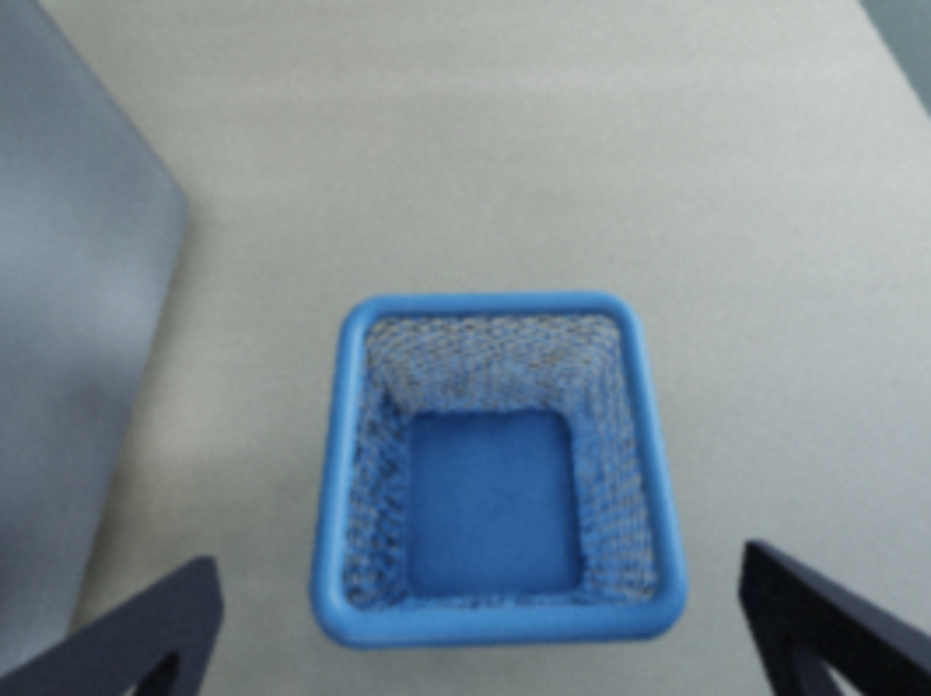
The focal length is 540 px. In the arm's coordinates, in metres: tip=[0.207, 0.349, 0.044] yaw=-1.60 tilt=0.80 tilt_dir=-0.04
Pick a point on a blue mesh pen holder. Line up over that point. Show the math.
Blue mesh pen holder: at (491, 571)
Going straight down, the gripper lands at: (482, 578)
Offset right in the image ≈ 0.003 m
Offset up in the image ≈ 0.002 m
Image right, in the arm's axes = (cos(yaw), sin(yaw)) = (cos(-1.60), sin(-1.60)) = (-0.029, -1.000)
Image up, in the arm's axes = (-sin(yaw), cos(yaw)) = (1.000, -0.029)
Move = offset right × image right + offset up × image up = 0.003 × (-0.029, -1.000) + 0.002 × (1.000, -0.029) = (0.002, -0.003) m
Target = tip + move = (0.207, 0.349) + (0.002, -0.003) = (0.209, 0.346) m
Distance to move = √(0.002² + (-0.003)²) = 0.004 m
Lined up already (within 0.02 m)? 0.004 < 0.02, so yes
